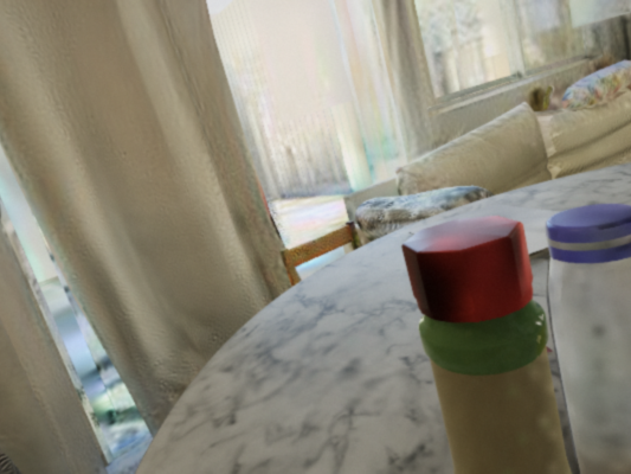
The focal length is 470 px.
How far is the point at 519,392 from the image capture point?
92 mm

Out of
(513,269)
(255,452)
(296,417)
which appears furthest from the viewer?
(296,417)

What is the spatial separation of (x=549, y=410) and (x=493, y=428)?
0.040 feet

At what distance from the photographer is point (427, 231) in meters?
0.103

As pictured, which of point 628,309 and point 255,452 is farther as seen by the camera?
point 255,452

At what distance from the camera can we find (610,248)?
0.199m

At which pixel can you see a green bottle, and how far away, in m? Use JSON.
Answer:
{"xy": [501, 410], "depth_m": 0.093}

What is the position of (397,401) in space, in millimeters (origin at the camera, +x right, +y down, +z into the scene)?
(59, 118, 342)

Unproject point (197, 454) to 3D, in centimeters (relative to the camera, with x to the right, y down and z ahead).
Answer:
(-8.7, 15.9, 34.2)

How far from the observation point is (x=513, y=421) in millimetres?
94

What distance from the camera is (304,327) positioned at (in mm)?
506

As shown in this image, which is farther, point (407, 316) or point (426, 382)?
point (407, 316)

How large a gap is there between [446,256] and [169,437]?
13.92 inches

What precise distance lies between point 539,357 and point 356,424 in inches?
10.17

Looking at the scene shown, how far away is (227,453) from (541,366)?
0.961 feet

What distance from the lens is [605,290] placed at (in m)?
0.197

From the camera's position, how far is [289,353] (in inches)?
18.00

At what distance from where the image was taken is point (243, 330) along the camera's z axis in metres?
0.545
